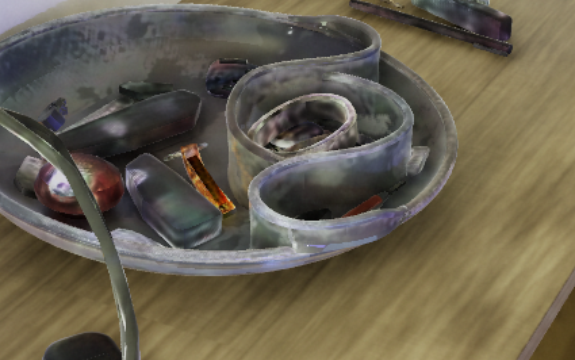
estimated 3D distance, the point at (225, 309) to the point at (545, 271) ... 168 millimetres
deeper of the point at (517, 31) and the point at (135, 177) ... the point at (517, 31)
the dark grey elongated block seen at (121, 126) range from camera ... 823 millimetres
depth at the point at (545, 271) ... 743 millimetres
lens-to-point at (393, 311) distance ... 712 millimetres
depth at the point at (301, 238) ... 685 millimetres
measured depth of the point at (225, 309) ... 713 millimetres
the point at (46, 232) depth (from camera) ... 691 millimetres
